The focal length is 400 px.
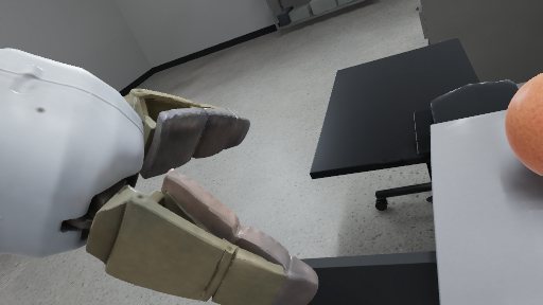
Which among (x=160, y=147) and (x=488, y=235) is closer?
(x=160, y=147)

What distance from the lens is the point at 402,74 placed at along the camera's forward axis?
1.174 metres

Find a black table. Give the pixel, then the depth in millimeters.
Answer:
[356, 144], 937 millimeters

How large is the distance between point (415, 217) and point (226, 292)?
1.520 m

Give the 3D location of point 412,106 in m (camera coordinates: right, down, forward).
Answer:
(0.347, -0.114, 0.989)

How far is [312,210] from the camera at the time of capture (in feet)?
6.140

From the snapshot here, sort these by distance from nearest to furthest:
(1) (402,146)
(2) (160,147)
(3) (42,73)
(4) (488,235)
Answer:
(3) (42,73) → (2) (160,147) → (4) (488,235) → (1) (402,146)

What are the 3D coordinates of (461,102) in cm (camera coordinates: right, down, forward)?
(39.6, -10.5, 83.4)

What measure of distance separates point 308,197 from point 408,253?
1.511 metres

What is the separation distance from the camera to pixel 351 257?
0.494m

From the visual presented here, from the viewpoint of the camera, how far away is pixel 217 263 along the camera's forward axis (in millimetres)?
172

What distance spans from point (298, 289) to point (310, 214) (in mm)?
1692

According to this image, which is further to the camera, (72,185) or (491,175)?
(491,175)

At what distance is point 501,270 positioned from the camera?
0.795 feet

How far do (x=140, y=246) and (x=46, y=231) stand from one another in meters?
0.037

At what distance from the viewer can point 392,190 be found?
1620 millimetres

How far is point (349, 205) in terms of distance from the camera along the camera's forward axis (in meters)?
1.791

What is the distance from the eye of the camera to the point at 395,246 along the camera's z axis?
4.878 feet
